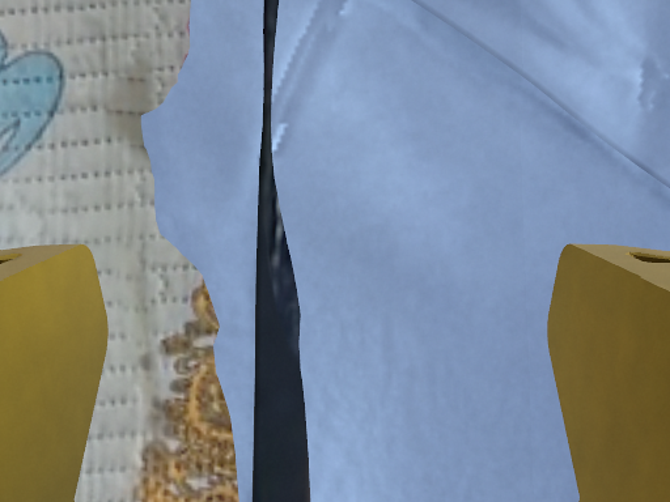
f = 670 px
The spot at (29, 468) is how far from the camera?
6.2 centimetres
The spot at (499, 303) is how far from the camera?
22.9 centimetres
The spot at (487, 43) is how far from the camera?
21.9 centimetres
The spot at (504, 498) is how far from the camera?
23.2 centimetres
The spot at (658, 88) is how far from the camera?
22.1 centimetres
